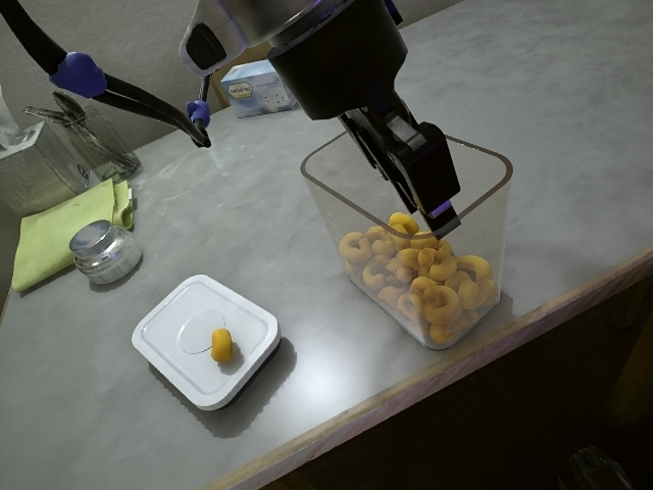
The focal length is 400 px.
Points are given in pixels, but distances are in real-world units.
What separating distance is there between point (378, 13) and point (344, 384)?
0.948ft

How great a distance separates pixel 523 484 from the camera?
2.927 feet

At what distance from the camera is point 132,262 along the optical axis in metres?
0.564

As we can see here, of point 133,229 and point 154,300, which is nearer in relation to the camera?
point 154,300

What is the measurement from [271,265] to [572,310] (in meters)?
0.321

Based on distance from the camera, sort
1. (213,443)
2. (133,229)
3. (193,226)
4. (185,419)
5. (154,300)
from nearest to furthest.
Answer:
1. (213,443)
2. (185,419)
3. (154,300)
4. (193,226)
5. (133,229)

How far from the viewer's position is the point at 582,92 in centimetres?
56.4

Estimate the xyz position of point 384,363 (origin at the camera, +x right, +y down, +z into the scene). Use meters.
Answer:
(0.052, 0.108, 0.363)

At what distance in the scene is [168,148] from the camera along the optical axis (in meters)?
0.823

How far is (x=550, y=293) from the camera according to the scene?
0.366 metres

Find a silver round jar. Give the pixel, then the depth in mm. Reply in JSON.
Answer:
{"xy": [113, 268], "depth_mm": 548}

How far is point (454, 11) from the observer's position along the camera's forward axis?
908 mm

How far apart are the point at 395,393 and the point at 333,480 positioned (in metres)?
0.811

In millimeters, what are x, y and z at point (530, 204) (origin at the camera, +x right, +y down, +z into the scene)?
(227, -45, 446)

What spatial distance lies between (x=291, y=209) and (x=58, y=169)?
1.513ft

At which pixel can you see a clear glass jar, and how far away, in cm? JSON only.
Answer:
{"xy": [101, 140], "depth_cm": 70.1}

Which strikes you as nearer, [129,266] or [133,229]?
[129,266]

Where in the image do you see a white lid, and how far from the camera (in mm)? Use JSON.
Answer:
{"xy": [176, 350], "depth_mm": 402}

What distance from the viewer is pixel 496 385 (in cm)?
105.4

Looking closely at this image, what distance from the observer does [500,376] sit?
106.7cm
